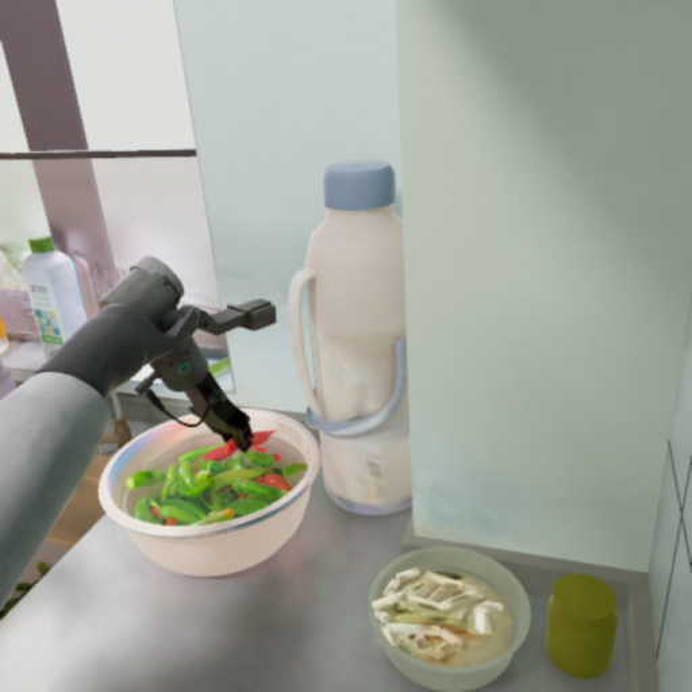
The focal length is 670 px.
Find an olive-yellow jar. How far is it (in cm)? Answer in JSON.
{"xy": [589, 652], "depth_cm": 64.9}
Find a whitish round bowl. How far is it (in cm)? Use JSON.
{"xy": [507, 594], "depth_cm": 74.1}
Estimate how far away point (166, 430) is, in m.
0.97
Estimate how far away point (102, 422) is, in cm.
55.9
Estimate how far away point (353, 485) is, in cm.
89.8
